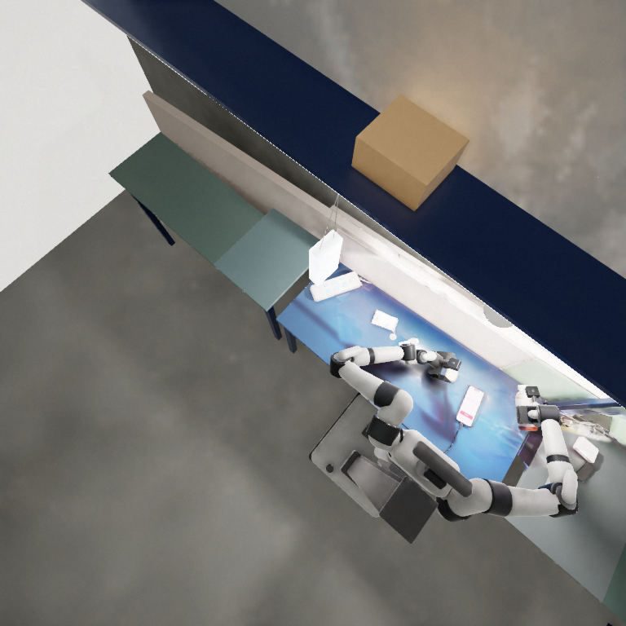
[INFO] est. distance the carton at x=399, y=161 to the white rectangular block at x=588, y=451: 54.4 in.
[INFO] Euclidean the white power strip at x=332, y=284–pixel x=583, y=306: 36.7 in.
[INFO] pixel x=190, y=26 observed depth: 50.4 in.
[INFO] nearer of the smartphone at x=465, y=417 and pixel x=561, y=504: Pixel x=561, y=504.
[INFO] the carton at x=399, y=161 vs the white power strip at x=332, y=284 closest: The carton.
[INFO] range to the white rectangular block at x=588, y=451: 57.5 in.
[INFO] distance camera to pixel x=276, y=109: 46.3 in.
